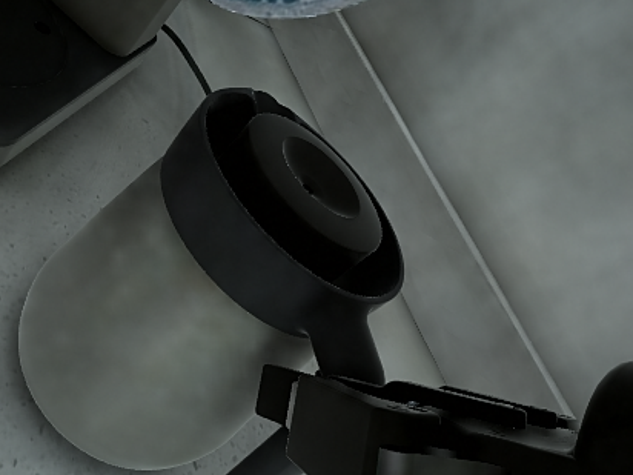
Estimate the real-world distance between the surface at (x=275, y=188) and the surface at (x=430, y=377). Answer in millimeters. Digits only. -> 457
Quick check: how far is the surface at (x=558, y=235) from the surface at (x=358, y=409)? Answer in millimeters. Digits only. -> 515
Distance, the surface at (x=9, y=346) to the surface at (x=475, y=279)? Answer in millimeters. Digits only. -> 482
